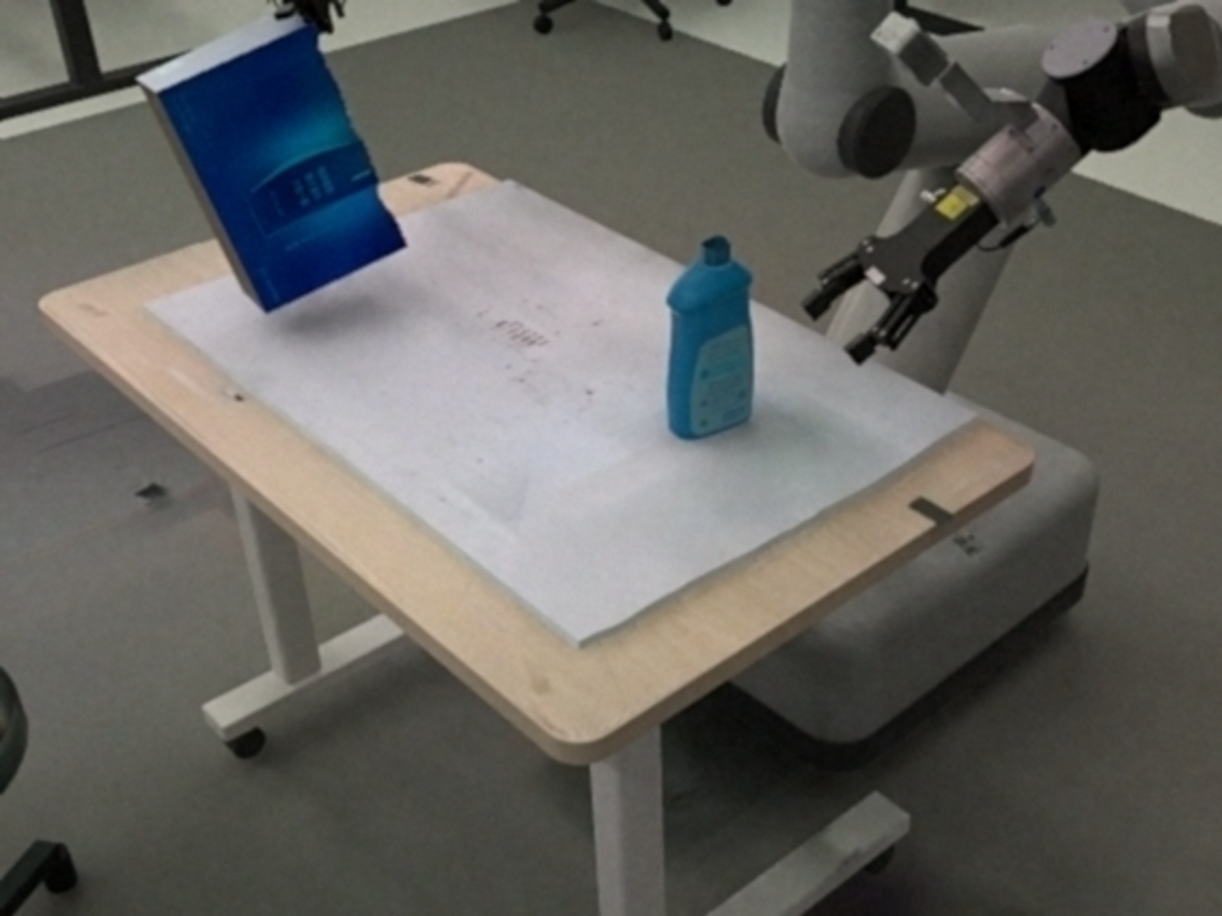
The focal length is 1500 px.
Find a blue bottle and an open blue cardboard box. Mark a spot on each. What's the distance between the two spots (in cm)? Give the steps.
Blue bottle: at (714, 404), depth ≈ 142.7 cm
Open blue cardboard box: at (281, 218), depth ≈ 153.5 cm
Difference across the image ≈ 48.3 cm
Depth difference = 153.5 - 142.7 = 10.8 cm
Straight-line distance = sqrt(difference across the image^2 + depth difference^2) = sqrt(48.3^2 + 10.8^2) = 49.5 cm
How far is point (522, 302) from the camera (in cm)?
167.5
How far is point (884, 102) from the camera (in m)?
1.633
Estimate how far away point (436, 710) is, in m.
2.101
